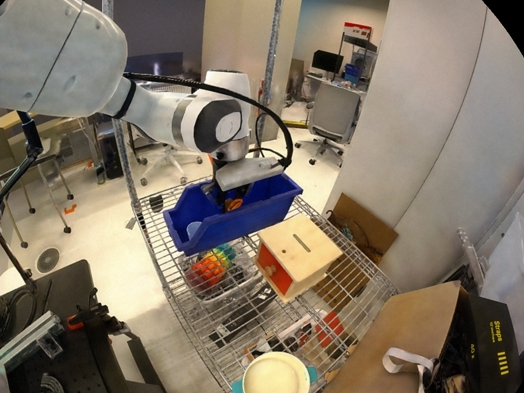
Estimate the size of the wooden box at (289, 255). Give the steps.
True span ≈ 18.3 cm
Endpoints: (263, 276), (322, 231)
Span in the image = √((322 − 263)² + (276 − 231)²) = 74 px
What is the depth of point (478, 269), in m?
0.48
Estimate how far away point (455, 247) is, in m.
0.76
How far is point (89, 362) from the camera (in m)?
0.30
